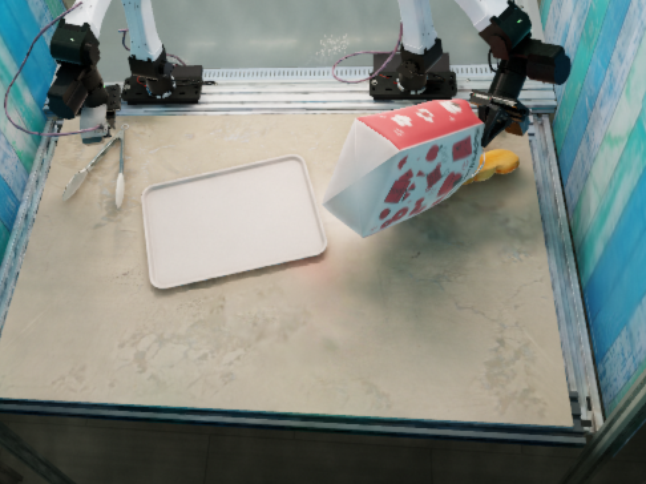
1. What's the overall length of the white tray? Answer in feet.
1.2 ft
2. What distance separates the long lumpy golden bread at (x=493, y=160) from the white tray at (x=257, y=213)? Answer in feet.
1.7 ft
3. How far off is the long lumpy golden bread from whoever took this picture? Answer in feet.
5.3 ft
